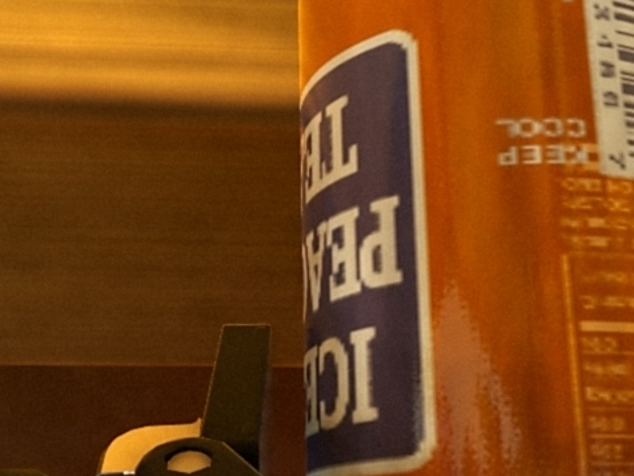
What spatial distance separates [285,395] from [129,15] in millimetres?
339

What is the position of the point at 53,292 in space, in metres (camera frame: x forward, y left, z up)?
(0.377, 0.091, -0.019)

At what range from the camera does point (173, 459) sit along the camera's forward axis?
0.12 metres

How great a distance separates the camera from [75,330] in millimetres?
433

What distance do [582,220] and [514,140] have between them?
13 millimetres

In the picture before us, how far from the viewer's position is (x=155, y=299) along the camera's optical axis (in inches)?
15.29

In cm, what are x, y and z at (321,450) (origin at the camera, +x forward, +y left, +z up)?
(13.9, -0.1, -2.7)

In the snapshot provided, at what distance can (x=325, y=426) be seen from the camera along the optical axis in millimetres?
139

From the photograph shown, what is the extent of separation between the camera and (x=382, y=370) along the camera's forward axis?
0.13m

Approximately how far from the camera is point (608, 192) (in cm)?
13.2

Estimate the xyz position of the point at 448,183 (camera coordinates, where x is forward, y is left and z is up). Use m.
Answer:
(0.133, -0.016, 0.007)

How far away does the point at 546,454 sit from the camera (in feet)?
0.40

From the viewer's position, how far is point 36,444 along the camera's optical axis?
492 mm

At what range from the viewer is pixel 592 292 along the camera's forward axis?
12.7cm

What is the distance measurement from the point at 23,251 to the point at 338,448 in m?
0.22
